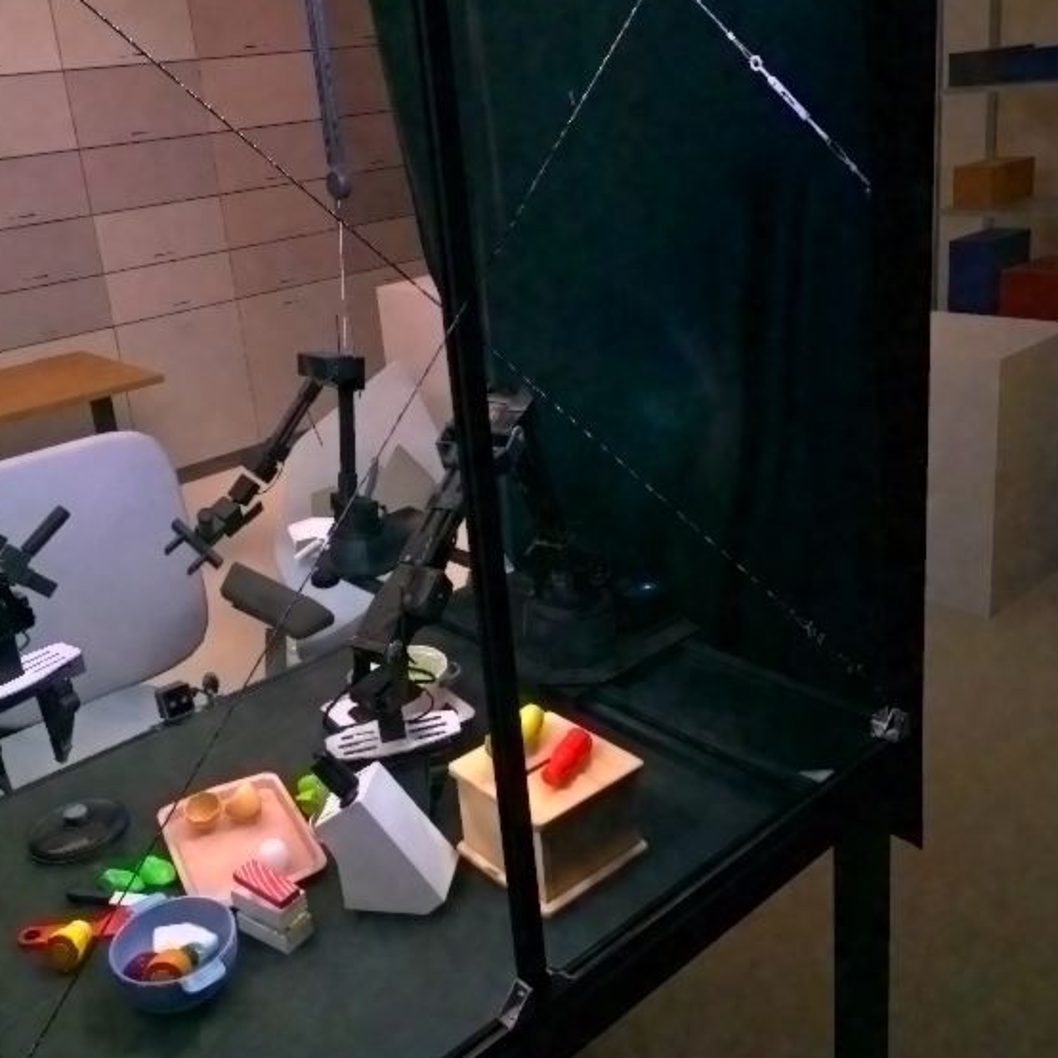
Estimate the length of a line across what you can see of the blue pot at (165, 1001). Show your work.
Physical span: about 12.3 cm
Edge pixels: (109, 948), (234, 958)
Span in pixels = sqrt((234 - 109)^2 + (958 - 948)^2) = 125 px
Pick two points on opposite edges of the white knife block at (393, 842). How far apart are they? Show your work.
Physical span: about 11.1 cm
Edge pixels: (342, 887), (425, 815)
Span in pixels = sqrt((425 - 342)^2 + (887 - 815)^2) = 110 px
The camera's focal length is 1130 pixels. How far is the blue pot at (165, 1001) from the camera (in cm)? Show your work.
Distance from the camera = focal length * physical span / span in pixels = 1130 * 12.3 / 125 = 111.2 cm
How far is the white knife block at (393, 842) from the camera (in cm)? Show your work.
Distance from the camera = focal length * physical span / span in pixels = 1130 * 11.1 / 110 = 114.0 cm
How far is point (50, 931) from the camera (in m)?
1.184
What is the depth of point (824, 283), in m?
1.277
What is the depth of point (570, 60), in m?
1.506
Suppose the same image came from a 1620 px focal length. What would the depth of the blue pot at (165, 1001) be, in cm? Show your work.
Distance from the camera = focal length * physical span / span in pixels = 1620 * 12.3 / 125 = 159.4 cm
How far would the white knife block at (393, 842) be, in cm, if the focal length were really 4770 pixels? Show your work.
Distance from the camera = focal length * physical span / span in pixels = 4770 * 11.1 / 110 = 481.3 cm
